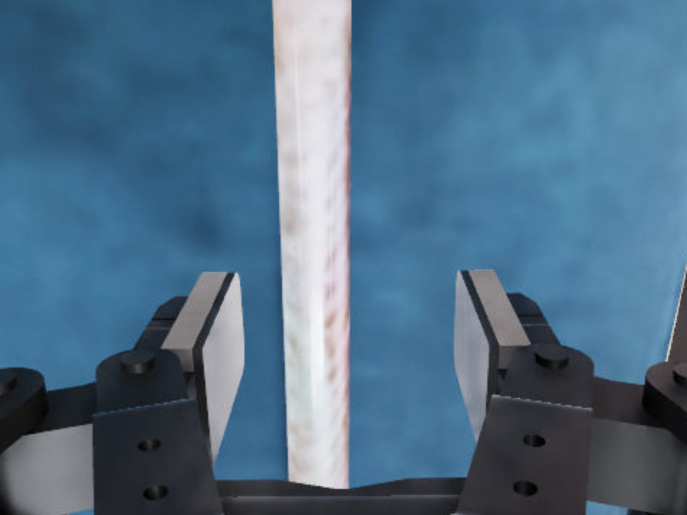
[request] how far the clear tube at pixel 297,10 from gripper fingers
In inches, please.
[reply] 2.4 inches.
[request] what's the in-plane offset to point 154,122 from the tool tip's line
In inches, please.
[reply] Left 1.6 inches; up 1.4 inches.
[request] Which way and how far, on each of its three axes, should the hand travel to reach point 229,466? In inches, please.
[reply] Left 1.2 inches; down 2.1 inches; forward 1.2 inches.
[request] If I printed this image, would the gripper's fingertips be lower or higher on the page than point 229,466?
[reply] Higher.
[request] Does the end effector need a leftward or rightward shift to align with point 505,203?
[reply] Right.
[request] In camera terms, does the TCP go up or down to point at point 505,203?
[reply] Up.
